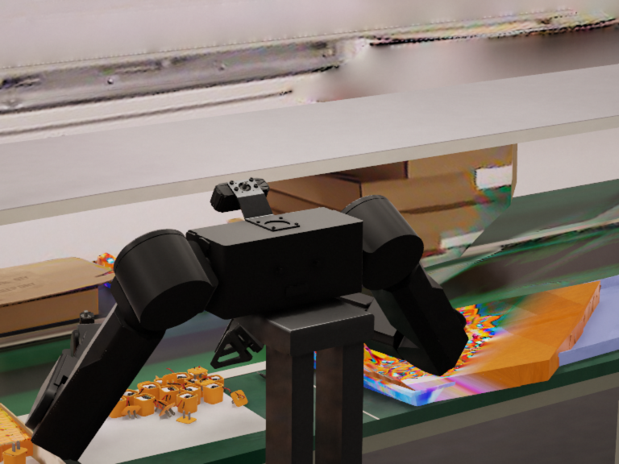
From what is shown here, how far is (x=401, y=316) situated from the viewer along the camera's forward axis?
3.087 m

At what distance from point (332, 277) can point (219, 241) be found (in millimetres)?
210

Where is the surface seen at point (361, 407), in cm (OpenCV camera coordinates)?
(8.1, 27.1, 282.9)

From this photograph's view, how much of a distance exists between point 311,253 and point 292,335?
0.546 ft

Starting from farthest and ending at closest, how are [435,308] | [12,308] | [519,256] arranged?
[519,256], [12,308], [435,308]

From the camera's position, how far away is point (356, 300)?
332.6 centimetres

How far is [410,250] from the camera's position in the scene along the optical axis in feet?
9.652

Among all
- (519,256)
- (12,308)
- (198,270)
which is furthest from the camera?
(519,256)

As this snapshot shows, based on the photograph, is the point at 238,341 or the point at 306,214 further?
the point at 238,341

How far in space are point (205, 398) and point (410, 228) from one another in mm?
816

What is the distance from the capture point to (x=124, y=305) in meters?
2.756

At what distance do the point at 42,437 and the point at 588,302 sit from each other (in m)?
1.560

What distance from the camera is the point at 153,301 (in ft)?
8.787

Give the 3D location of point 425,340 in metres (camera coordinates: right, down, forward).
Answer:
(0.201, 0.187, 3.158)

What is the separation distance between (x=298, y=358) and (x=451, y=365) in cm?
58.7

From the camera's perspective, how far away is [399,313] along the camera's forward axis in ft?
10.100

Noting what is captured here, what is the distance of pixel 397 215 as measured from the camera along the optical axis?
2944 millimetres

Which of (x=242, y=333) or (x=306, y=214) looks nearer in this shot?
(x=306, y=214)

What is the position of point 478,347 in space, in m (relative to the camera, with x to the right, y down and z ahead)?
(0.350, 0.240, 3.786)

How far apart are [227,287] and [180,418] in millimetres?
813

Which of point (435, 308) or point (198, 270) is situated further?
point (435, 308)

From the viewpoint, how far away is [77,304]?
407.4cm

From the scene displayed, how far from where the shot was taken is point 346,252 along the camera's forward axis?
2856 mm
